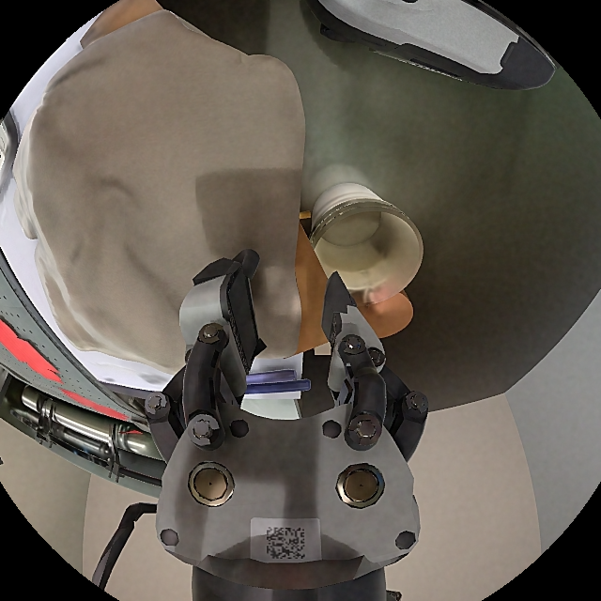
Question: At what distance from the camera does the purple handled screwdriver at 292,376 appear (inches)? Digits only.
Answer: 7.6

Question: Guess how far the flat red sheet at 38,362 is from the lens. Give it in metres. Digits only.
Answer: 0.227

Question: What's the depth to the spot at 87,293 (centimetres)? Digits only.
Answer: 12.5

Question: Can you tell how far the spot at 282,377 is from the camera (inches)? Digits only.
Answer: 7.6

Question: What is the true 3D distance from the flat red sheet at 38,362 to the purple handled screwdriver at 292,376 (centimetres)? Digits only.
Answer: 44.7

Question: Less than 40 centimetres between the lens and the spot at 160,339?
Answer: yes

